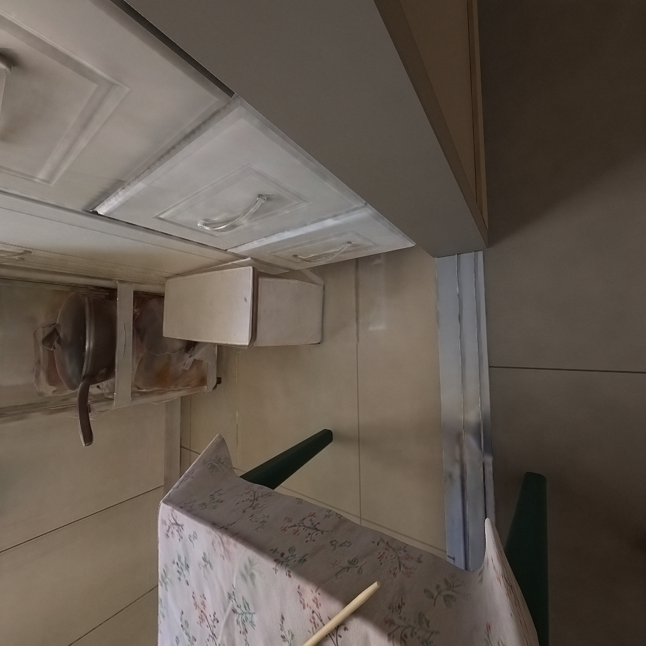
### Pick the nearer of the chopstick @ 322,631 and point 555,524. Answer in JSON.
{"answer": "chopstick @ 322,631"}

### In this picture, how far from the camera is the small stool @ 257,305 (millimetres)? Answer in JSON.
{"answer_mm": 607}

### In the actual world, the small stool @ 257,305 is how far from the chopstick @ 322,631 (millimetres)? Answer in JSON.
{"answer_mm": 492}

### How far is point 528,83 away from point 187,24 (millimetres)? Answer in JSON.
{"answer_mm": 664}

